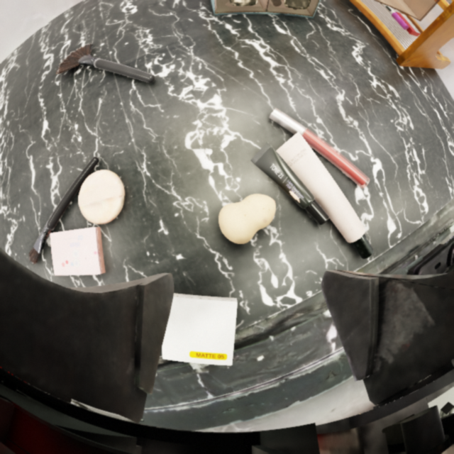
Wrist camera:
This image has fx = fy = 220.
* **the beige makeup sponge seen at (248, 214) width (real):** 3.2 cm
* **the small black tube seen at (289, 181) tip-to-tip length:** 7.4 cm
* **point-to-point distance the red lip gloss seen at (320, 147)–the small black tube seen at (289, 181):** 5.6 cm
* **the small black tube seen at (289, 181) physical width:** 2.1 cm
